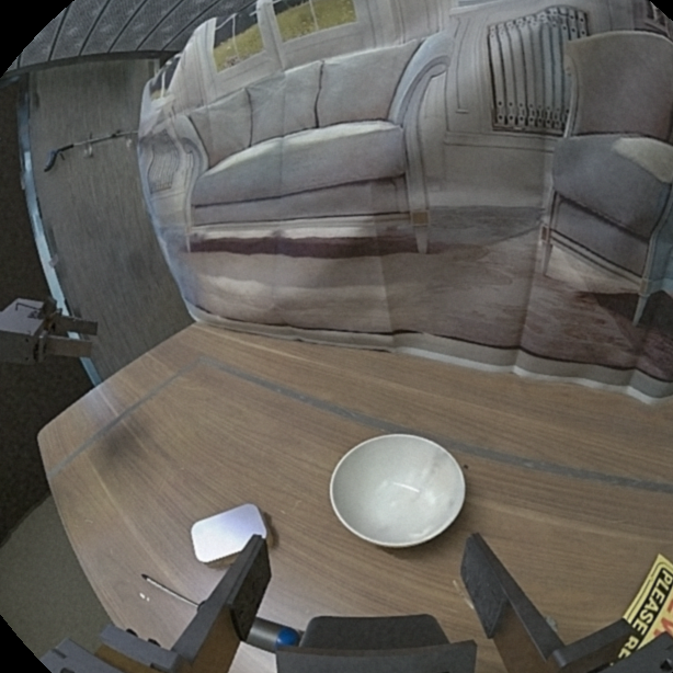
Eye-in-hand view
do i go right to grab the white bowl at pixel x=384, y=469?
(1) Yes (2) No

(1) Yes

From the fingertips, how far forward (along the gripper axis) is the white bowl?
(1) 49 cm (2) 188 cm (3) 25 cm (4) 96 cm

(3) 25 cm

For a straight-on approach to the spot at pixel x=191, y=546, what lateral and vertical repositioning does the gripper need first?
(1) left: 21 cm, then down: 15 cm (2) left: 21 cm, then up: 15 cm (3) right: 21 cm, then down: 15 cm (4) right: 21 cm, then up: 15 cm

(1) left: 21 cm, then down: 15 cm

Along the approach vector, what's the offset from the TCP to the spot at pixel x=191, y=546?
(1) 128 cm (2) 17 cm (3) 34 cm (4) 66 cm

(2) 17 cm

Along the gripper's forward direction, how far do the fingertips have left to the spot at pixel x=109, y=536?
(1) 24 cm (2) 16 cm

(2) 16 cm

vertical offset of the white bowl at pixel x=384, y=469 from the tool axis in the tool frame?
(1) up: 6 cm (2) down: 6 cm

(2) down: 6 cm

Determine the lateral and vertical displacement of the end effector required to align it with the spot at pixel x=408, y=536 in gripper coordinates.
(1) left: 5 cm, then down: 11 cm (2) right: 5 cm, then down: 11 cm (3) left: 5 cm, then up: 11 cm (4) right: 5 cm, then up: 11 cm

(2) right: 5 cm, then down: 11 cm

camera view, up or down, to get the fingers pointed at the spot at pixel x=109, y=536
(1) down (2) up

(1) down

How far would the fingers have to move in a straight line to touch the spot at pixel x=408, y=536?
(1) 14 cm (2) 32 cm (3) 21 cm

(3) 21 cm

